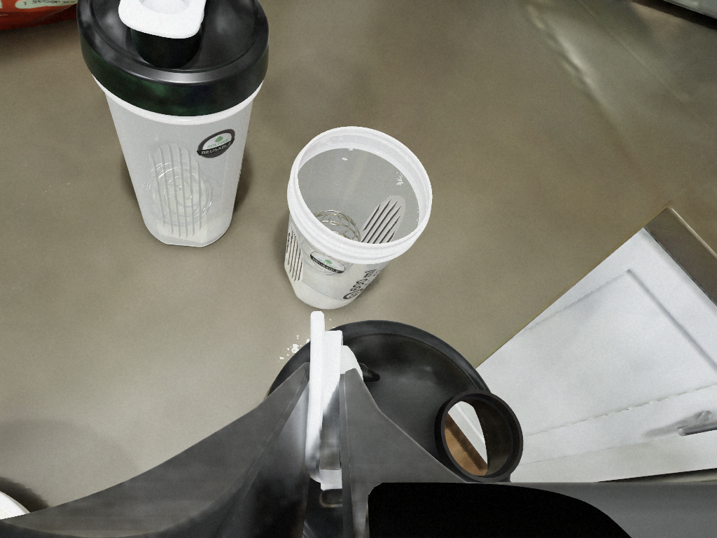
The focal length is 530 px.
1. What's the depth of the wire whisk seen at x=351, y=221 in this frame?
About 423 millimeters.
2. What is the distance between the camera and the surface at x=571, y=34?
About 679 millimeters.
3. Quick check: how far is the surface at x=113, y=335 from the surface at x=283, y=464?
About 344 millimeters.
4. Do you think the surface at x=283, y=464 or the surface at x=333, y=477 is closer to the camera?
The surface at x=283, y=464.
